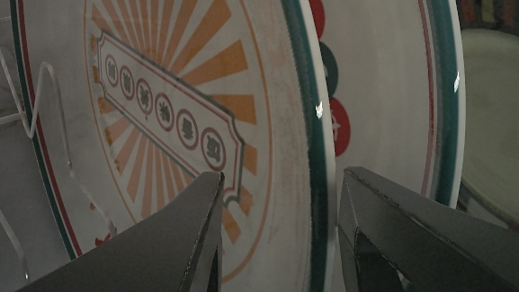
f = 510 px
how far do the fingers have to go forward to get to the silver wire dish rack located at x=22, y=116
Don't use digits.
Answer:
one hundred thirty-two millimetres
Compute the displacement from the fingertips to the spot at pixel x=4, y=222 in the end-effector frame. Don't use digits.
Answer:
left: eighty-two millimetres, down: forty-one millimetres, forward: forty-five millimetres
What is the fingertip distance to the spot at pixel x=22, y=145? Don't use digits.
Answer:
two hundred millimetres
